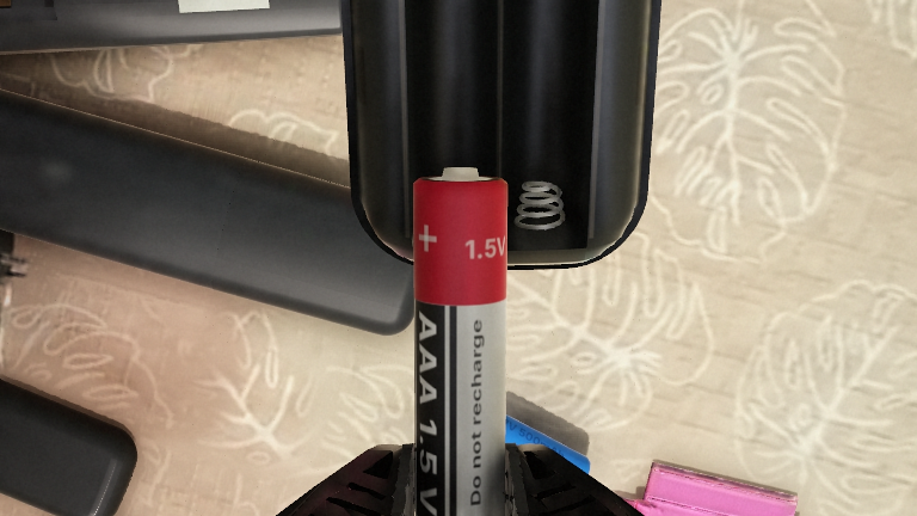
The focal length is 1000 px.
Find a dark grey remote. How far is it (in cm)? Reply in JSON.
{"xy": [108, 215], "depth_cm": 33.8}
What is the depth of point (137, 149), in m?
0.34
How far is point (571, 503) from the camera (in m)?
0.10
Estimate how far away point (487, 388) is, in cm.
10.9
